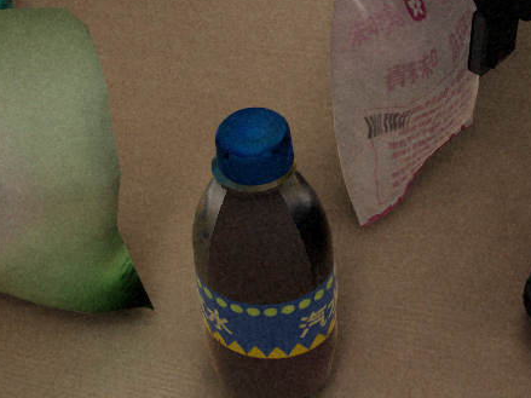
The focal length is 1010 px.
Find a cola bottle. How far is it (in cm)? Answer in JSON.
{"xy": [246, 244], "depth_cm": 40.7}
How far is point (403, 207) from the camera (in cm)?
56.7
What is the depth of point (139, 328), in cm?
52.9
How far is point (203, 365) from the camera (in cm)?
50.6
